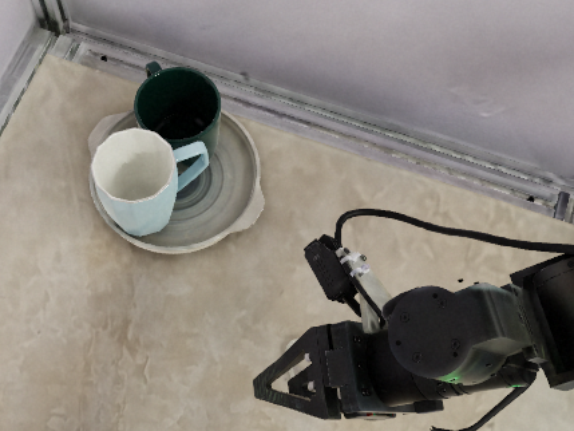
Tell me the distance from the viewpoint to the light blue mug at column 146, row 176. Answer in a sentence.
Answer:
I'd estimate 950 millimeters.
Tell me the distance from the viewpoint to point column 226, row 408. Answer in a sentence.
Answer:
I'd estimate 893 millimeters.
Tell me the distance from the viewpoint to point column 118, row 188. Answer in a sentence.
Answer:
I'd estimate 944 millimeters.
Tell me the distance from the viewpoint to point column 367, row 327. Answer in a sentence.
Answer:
I'd estimate 667 millimeters.
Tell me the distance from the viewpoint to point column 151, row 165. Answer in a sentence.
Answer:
I'd estimate 931 millimeters.
